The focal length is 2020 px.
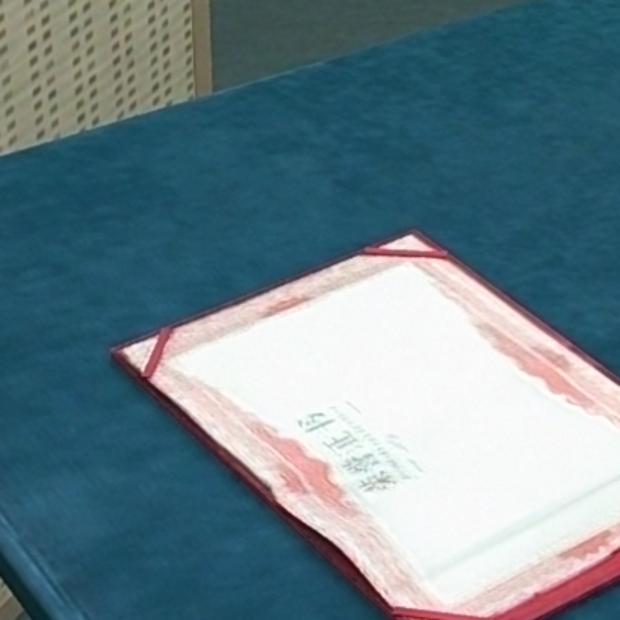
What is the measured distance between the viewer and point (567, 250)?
1.257 metres

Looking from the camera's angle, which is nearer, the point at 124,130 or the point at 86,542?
the point at 86,542

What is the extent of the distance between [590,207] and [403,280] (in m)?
0.155

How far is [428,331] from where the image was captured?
117.3 centimetres

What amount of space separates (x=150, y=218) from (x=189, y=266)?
6.3 cm

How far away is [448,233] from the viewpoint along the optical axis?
1.275 m

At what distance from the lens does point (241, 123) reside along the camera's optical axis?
139.4 centimetres

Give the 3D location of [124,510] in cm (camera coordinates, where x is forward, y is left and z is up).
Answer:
(105.8, 9.7, -10.5)

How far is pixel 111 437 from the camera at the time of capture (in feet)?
3.638

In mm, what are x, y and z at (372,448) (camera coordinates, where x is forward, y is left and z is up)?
(1086, -34, -74)

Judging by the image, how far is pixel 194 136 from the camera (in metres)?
1.379

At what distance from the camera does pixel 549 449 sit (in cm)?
107.9

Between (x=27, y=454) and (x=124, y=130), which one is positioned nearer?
(x=27, y=454)

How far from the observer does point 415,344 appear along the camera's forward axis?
1.164 m

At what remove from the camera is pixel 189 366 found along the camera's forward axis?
3.770ft

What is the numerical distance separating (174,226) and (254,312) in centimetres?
12.0

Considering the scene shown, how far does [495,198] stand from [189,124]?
0.225 m

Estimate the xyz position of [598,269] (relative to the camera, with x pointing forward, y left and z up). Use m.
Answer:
(1.238, -0.177, 0.025)

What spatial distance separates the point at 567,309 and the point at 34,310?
0.317m

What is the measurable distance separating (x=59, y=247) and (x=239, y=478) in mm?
260
